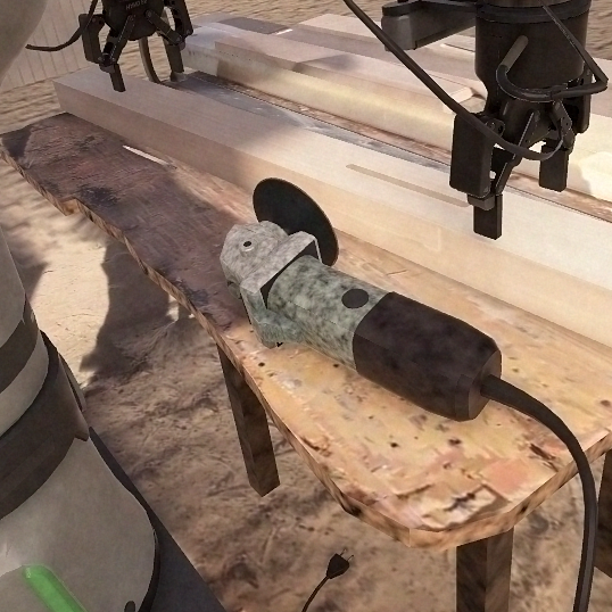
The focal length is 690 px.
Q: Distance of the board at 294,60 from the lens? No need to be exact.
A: 0.96 m
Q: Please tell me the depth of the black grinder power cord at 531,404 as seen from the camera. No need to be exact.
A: 0.43 m
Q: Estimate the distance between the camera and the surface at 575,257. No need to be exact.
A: 0.52 m
